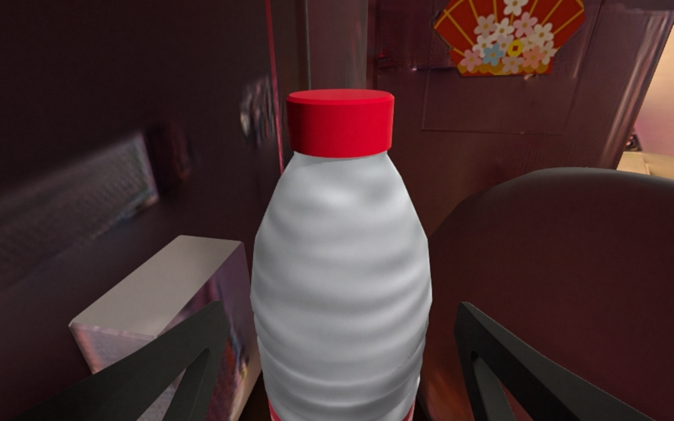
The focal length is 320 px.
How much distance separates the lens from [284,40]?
404 mm

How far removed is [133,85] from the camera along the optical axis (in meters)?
0.186

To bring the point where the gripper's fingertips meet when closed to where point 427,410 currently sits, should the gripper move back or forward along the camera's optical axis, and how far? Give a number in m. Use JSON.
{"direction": "forward", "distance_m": 0.053}

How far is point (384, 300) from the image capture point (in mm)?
86

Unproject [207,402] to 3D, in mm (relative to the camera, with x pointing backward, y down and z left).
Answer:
(-97, 58, 39)

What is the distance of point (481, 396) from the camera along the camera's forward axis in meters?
0.089

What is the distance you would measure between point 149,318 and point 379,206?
0.114 m

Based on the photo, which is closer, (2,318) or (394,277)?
(394,277)

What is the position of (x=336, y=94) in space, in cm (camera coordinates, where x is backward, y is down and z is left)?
(-8.7, -3.2, 0.0)

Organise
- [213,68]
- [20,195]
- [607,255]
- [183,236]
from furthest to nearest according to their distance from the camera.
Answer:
1. [213,68]
2. [183,236]
3. [20,195]
4. [607,255]

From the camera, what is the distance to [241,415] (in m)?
0.208

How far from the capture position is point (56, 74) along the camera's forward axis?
14.4 cm

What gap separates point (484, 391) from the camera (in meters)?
0.090

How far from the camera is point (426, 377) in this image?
0.504 feet

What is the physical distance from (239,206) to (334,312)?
261 mm

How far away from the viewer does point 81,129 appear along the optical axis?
0.158 m

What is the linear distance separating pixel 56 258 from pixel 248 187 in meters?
0.198

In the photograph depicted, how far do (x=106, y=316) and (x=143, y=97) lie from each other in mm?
129

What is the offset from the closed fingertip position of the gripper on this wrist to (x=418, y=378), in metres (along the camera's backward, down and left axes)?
(-0.014, 0.029, -0.031)

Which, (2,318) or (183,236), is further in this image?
(183,236)

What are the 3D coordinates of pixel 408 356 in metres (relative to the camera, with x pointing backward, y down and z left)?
(-0.099, 0.045, -0.022)

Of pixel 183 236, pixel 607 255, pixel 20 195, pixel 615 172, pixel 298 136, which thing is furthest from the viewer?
pixel 183 236

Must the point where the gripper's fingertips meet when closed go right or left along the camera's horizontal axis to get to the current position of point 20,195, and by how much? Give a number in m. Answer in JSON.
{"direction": "left", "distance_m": 0.134}

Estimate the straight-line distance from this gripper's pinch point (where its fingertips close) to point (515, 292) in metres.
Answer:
0.067

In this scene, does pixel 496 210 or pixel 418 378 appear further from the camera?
pixel 496 210

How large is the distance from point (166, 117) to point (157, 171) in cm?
3.7
